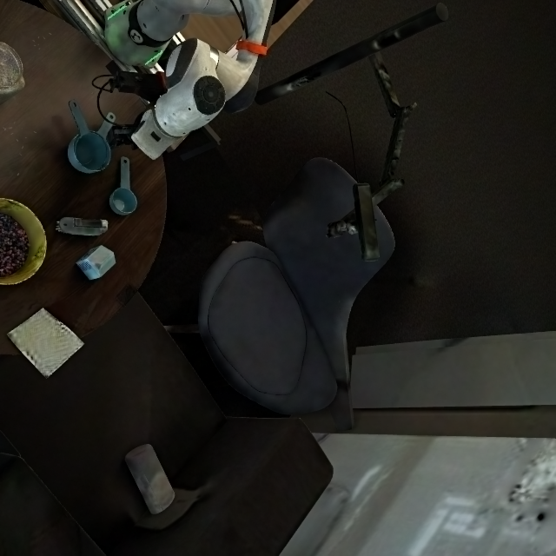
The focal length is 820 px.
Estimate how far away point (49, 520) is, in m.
2.007
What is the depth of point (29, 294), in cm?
171.5
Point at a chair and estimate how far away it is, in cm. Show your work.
Pixel: (288, 308)
Edge pixels: (251, 399), (322, 158)
Size in the image = √((322 − 251)² + (399 − 158)²) = 251 px
Real size ≈ 84.9 cm
Distance = focal length × real size / size in the image = 820 × 84.9 / 251 = 277.4 cm
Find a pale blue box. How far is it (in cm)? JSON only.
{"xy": [98, 261], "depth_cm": 174.6}
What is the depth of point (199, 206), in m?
3.336
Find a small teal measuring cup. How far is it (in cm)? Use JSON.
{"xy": [119, 200], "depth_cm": 187.3}
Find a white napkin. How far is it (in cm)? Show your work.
Pixel: (43, 343)
Edge pixels: (26, 320), (65, 361)
Size in the image = √((65 − 26)² + (361 − 320)²) = 57 px
Real size ≈ 12.0 cm
Distance = focal length × real size / size in the image = 820 × 12.0 / 57 = 172.6 cm
